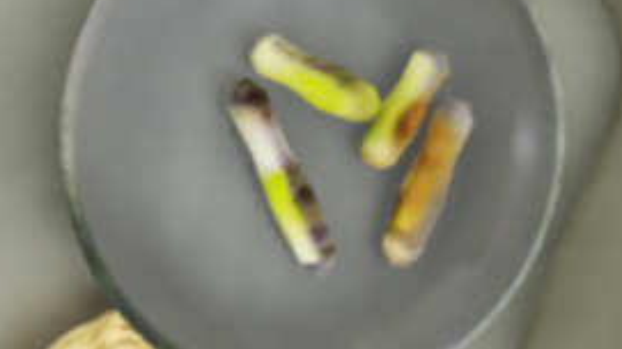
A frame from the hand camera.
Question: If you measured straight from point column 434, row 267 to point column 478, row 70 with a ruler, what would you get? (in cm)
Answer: Approximately 4.2 centimeters.

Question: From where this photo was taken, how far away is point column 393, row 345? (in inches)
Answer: That's 5.3 inches.

